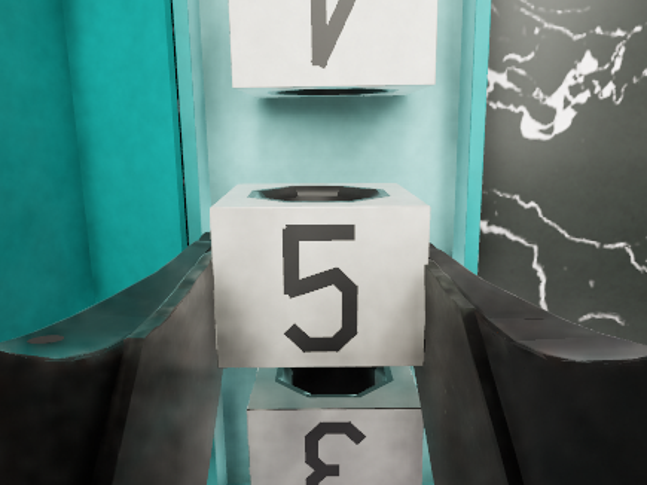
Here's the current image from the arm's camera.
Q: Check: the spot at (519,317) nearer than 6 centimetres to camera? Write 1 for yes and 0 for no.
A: 0
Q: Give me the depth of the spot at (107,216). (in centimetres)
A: Around 17.1 centimetres
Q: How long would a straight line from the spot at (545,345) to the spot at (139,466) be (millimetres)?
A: Around 57 millimetres
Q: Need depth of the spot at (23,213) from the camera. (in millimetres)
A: Around 154 millimetres
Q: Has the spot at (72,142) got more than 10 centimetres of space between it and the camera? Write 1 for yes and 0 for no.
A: 1
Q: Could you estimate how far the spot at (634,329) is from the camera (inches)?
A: Around 7.6 inches
